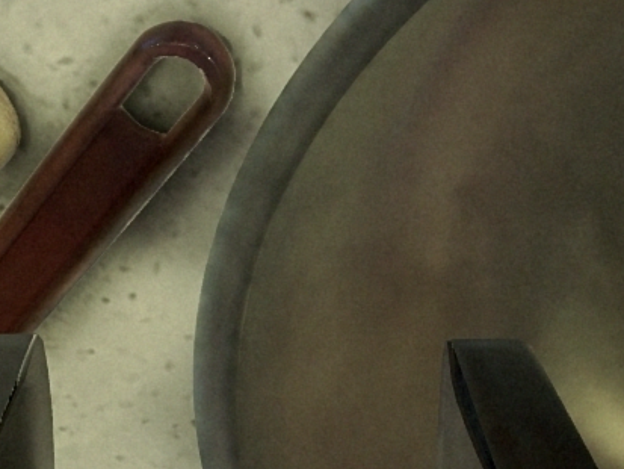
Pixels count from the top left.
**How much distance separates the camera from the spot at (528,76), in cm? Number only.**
23.0

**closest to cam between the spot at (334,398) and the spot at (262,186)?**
spot at (262,186)

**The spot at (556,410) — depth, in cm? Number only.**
9.1

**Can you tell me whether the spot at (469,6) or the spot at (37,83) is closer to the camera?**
spot at (469,6)

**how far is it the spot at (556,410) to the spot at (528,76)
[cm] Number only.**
14.5

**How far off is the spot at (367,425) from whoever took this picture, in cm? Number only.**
23.4

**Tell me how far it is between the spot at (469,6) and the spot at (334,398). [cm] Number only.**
6.7

